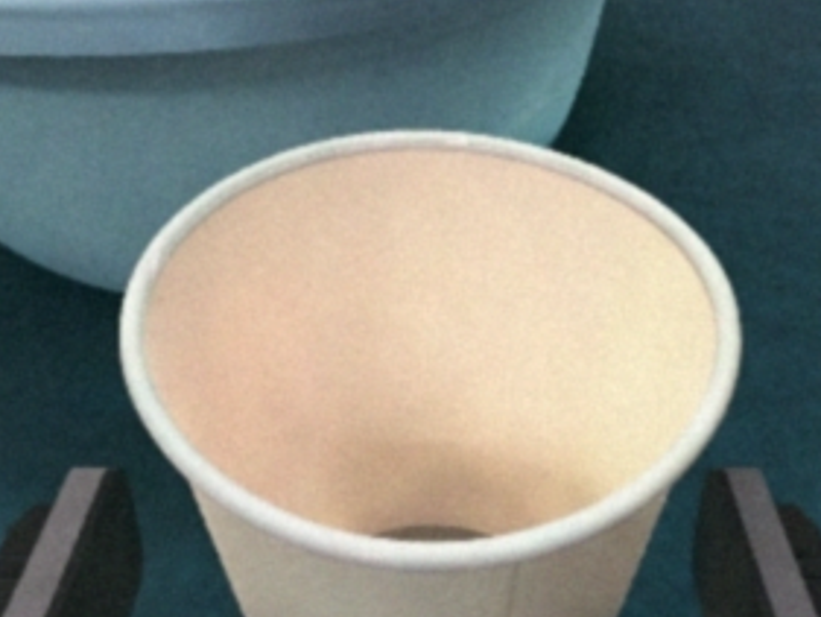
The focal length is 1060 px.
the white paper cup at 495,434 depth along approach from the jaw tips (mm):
21
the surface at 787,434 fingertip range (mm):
101
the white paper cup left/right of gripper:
right
